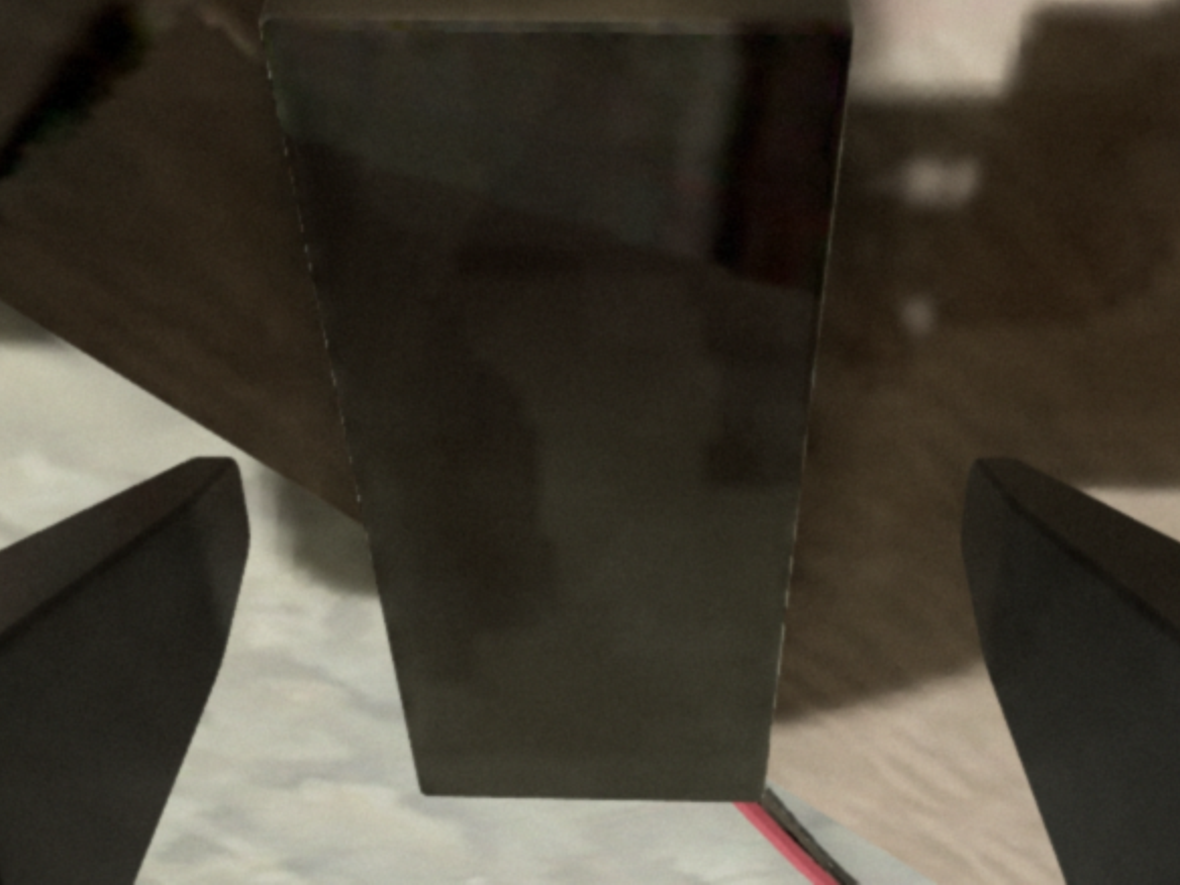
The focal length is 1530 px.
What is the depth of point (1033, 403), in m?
0.159
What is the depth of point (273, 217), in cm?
14.3
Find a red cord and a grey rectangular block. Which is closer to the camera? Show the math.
Red cord: at (813, 871), depth ≈ 26.7 cm
Grey rectangular block: at (548, 77), depth ≈ 10.9 cm
Depths: 10.9 < 26.7
Closer: grey rectangular block
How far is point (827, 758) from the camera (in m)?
0.212
